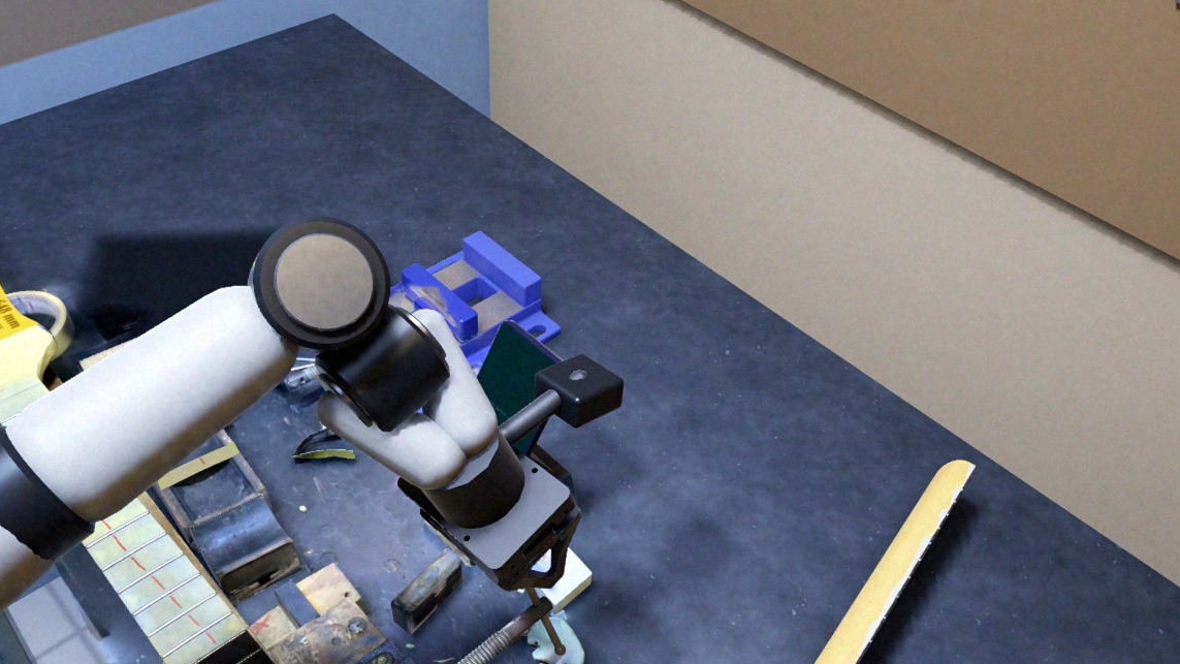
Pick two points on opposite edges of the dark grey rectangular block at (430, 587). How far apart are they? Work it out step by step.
Actual span ≈ 7.0 cm
Edges: (396, 623), (459, 559)
Span in the image = √((459 − 396)² + (623 − 559)²) = 90 px
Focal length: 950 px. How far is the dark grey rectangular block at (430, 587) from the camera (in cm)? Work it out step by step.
Depth = focal length × actual span ÷ span in the image = 950 × 7.0 ÷ 90 = 73.9 cm
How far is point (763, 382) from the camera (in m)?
0.964
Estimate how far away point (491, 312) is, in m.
0.965
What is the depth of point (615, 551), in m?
0.819
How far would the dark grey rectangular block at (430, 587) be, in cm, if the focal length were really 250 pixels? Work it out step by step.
Depth = focal length × actual span ÷ span in the image = 250 × 7.0 ÷ 90 = 19.4 cm
